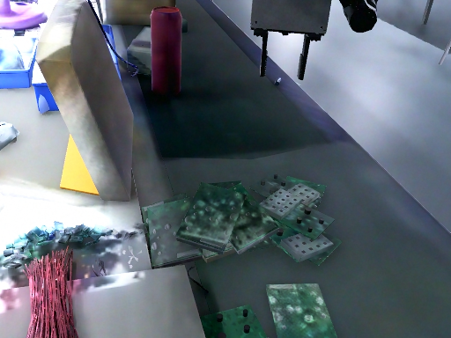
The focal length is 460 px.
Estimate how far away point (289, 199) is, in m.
0.58
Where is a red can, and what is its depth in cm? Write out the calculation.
Location: (169, 29)
Edge pixels: (166, 6), (166, 96)
Size in the image = 96 - 6 = 90 px
True size ≈ 16.5 cm
Depth = focal length · true size / size in the image = 460 · 16.5 / 90 = 84.3 cm
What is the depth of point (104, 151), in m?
0.54
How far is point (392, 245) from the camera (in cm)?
56.8
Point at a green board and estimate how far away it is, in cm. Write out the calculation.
Location: (199, 225)
Edge pixels: (188, 208), (234, 226)
Size in the image = √((234 - 188)² + (226 - 208)²) = 49 px
True size ≈ 5.7 cm
Depth = focal length · true size / size in the image = 460 · 5.7 / 49 = 53.5 cm
